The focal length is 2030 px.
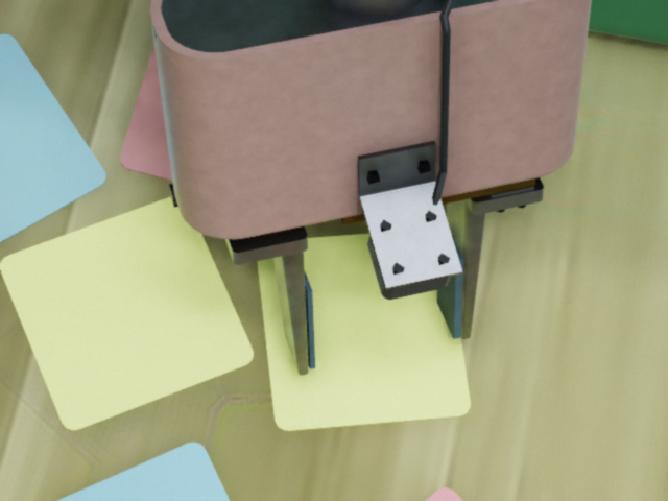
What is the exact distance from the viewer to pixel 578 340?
0.80 metres

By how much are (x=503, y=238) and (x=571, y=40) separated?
0.15 meters

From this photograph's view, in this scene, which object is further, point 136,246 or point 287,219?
point 136,246

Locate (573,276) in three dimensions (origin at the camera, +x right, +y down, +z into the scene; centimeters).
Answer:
(9.5, 1.0, 80.6)

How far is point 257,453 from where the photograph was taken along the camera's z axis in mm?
767

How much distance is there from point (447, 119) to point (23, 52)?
0.22 meters

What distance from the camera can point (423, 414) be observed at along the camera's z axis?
0.78m

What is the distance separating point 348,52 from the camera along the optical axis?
0.65 meters

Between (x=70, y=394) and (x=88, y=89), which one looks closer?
(x=70, y=394)

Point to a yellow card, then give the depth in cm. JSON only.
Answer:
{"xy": [157, 323], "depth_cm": 78.1}

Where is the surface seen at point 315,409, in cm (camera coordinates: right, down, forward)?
(-0.7, 6.1, 77.4)

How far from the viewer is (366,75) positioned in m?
0.66

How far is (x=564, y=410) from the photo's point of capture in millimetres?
784

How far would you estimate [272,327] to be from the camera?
2.574ft

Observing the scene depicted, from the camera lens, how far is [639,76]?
842 millimetres

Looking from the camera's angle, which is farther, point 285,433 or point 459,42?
point 285,433

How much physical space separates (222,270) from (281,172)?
123 mm

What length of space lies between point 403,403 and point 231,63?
191 millimetres
